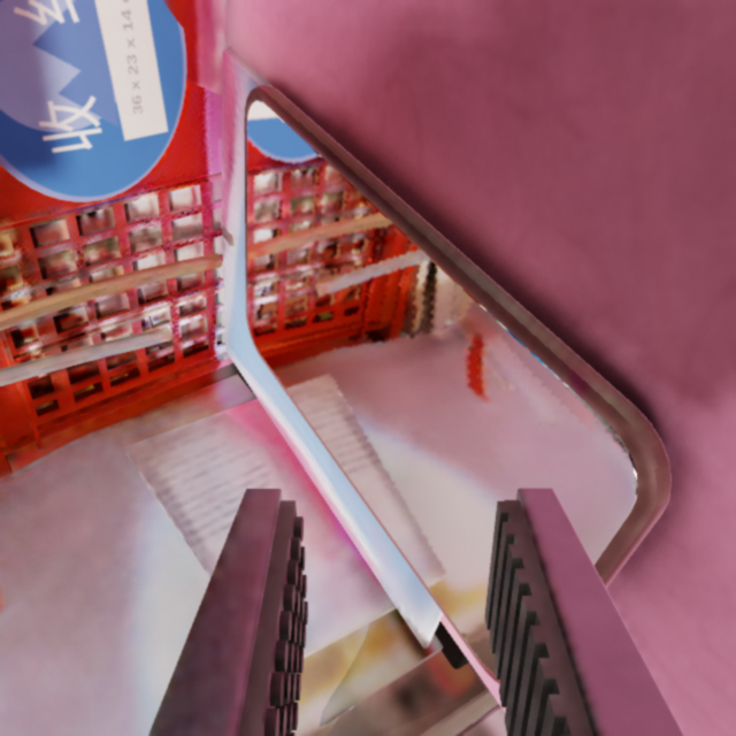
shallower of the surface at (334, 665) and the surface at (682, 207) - the surface at (682, 207)
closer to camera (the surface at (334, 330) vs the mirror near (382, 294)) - the mirror near (382, 294)
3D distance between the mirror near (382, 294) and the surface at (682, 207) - 4 in
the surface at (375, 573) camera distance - 11 in
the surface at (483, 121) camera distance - 6 in
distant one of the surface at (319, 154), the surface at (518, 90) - the surface at (319, 154)
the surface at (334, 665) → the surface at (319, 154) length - 8 in
